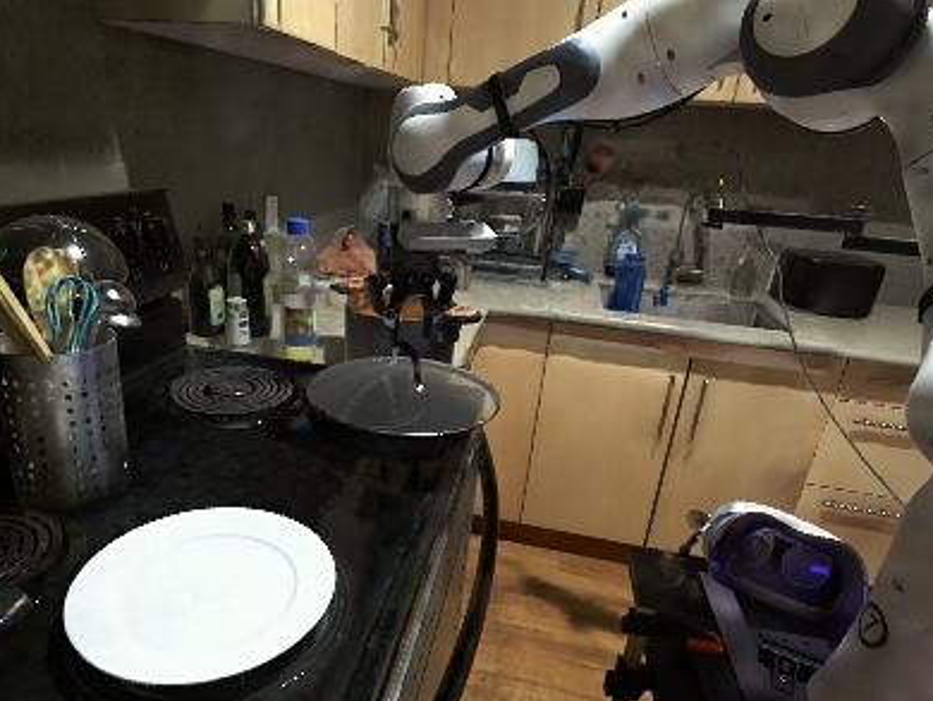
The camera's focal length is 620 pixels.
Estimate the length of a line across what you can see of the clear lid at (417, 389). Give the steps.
Actual size ≈ 30.4 cm
Edge pixels: (306, 389), (495, 389)
Apparent size = 495 - 306 = 189 px
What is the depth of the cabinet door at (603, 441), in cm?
183.2
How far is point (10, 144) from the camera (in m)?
0.87
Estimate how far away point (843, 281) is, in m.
1.83
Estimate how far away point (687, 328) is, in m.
1.67
